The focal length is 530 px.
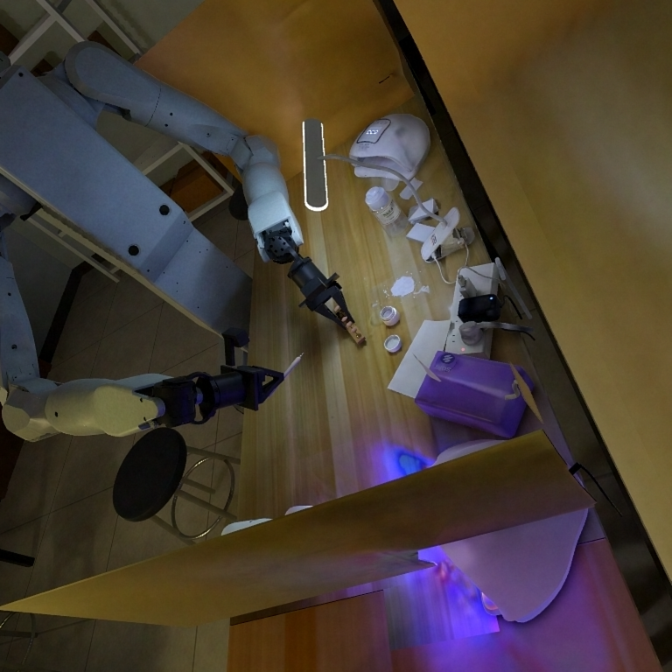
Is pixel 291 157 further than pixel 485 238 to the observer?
No

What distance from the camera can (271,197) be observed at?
1180 millimetres

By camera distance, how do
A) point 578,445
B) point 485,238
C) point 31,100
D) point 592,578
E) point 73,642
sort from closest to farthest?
1. point 592,578
2. point 31,100
3. point 578,445
4. point 485,238
5. point 73,642

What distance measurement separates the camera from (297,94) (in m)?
1.449

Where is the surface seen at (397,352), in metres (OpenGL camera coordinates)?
(0.118, -0.031, -1.022)

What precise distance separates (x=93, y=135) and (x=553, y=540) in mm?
1126

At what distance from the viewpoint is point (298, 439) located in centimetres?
104.9

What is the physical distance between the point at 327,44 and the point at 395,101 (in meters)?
0.244

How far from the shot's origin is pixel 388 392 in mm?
983

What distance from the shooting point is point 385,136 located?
4.179 ft

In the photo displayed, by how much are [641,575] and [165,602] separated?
3.544ft

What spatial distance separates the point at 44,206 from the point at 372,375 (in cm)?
80.1

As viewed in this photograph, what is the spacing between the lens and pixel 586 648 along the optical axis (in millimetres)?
619

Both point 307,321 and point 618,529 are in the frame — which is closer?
point 307,321

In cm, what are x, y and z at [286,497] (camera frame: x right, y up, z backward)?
(-9.2, -29.9, -99.1)

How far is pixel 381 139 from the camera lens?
127.3cm

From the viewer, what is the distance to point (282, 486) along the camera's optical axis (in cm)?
101.0

